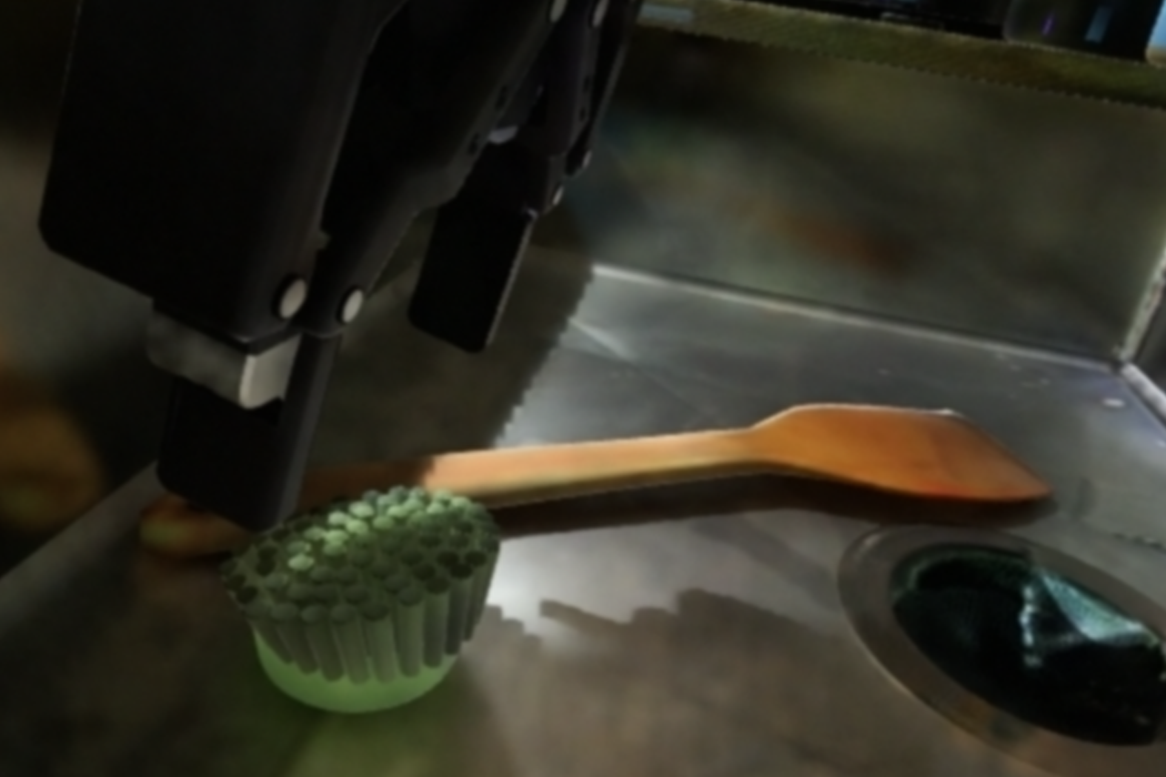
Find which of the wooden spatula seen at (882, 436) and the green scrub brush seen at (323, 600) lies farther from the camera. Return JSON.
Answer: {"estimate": "wooden spatula"}
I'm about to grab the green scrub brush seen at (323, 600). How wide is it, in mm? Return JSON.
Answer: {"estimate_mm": 59}
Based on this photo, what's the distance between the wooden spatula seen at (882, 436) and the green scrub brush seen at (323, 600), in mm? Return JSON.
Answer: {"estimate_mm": 242}
